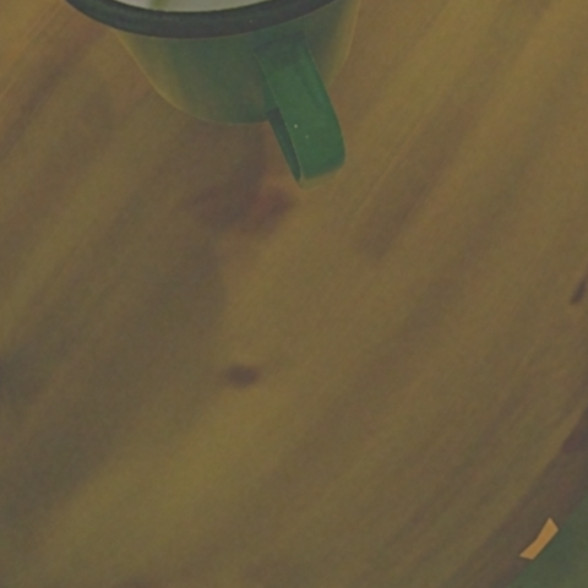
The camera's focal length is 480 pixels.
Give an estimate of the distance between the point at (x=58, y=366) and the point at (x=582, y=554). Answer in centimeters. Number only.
112.1
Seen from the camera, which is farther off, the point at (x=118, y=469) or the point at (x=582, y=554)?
point at (x=582, y=554)
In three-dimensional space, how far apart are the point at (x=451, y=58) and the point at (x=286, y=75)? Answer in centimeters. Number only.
15.9
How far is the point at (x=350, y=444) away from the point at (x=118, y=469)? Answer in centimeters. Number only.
11.8
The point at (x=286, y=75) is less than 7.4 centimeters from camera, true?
no
